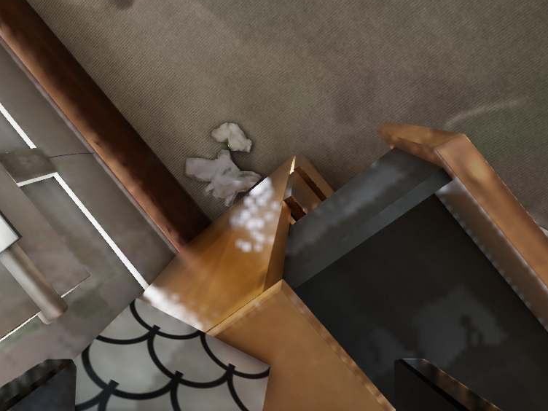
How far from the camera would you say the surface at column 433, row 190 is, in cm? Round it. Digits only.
26
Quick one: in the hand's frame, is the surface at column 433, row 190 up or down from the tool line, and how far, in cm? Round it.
7 up
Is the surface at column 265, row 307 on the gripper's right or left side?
right
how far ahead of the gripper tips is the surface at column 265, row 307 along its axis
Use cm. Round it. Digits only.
15
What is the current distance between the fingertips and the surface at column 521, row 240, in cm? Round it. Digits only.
24
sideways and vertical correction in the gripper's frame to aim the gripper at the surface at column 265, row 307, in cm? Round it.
2 right; 1 down
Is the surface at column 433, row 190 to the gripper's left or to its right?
right
